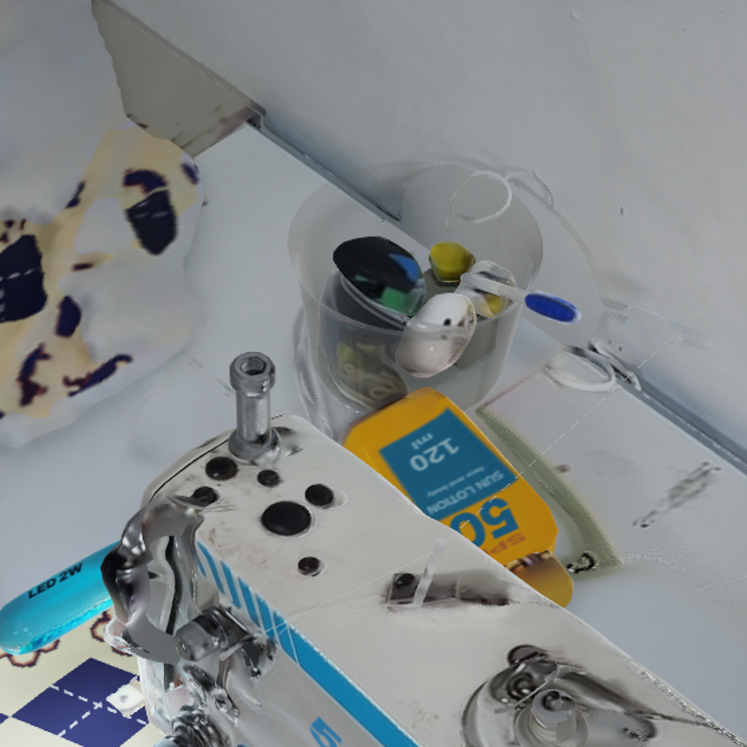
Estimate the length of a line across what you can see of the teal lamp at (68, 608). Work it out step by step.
Real span ≈ 2.3 cm
Endpoints: (50, 577), (79, 626)
Apparent span = √((79 − 50)² + (626 − 577)²) = 57 px
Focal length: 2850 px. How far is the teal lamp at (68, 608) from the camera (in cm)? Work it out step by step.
Distance = focal length × real span / apparent span = 2850 × 2.3 / 57 = 115.0 cm
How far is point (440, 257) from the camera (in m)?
1.41
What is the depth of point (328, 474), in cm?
108.1
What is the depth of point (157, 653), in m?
1.09
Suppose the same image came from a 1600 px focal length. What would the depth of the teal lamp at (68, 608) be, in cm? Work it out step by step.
Distance = focal length × real span / apparent span = 1600 × 2.3 / 57 = 64.6 cm
